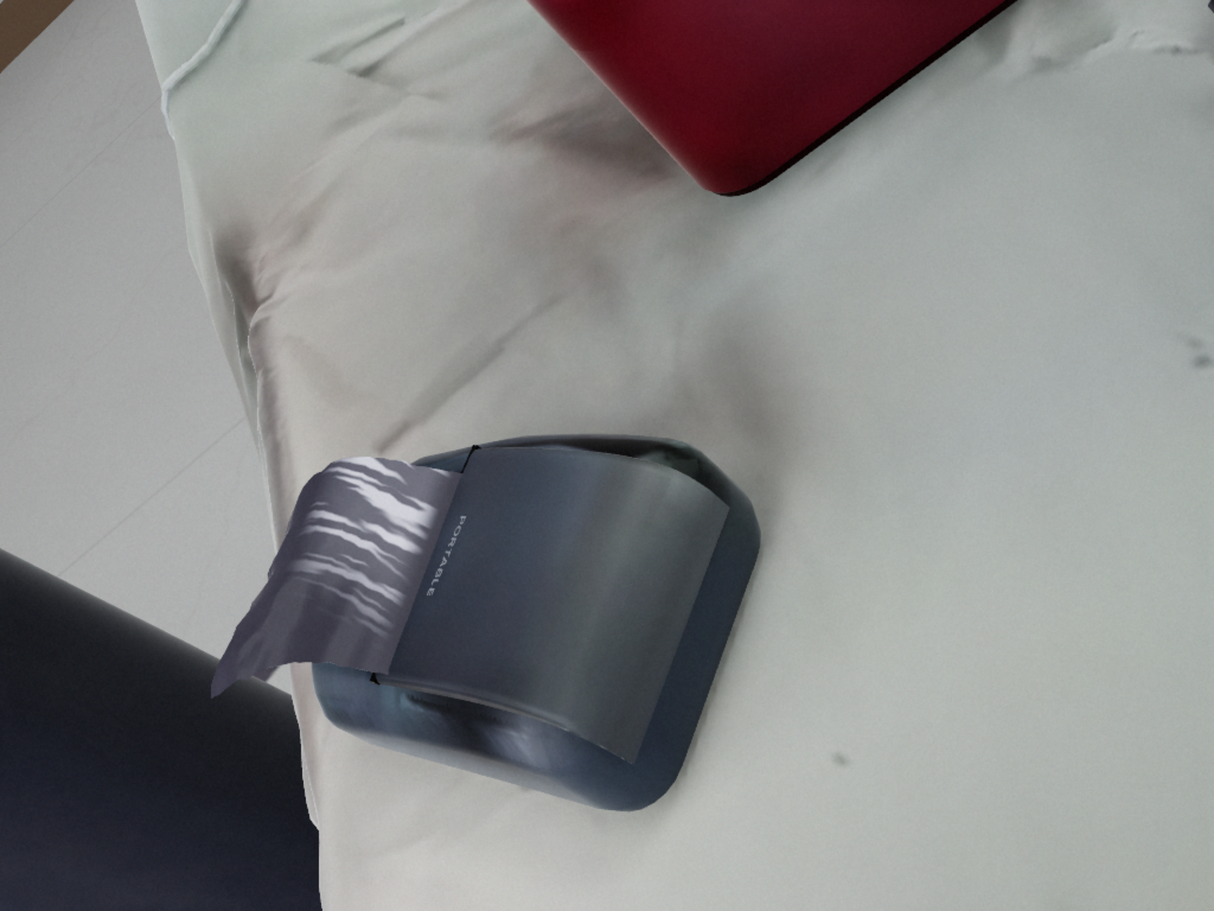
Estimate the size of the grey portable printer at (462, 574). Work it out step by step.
Physical size ≈ 12.5 cm
Opposite edges: (288, 524), (724, 649)
Size in pixels = √((724 - 288)² + (649 - 524)²) = 454 px
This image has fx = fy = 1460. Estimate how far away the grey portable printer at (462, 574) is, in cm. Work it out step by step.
Distance = focal length · physical size / size in pixels = 1460 · 12.5 / 454 = 40.2 cm
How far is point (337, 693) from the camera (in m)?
0.41
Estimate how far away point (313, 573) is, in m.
0.39
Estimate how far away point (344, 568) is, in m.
0.40
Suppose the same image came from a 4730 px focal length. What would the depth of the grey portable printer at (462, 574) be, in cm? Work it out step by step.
Distance = focal length · physical size / size in pixels = 4730 · 12.5 / 454 = 130.2 cm
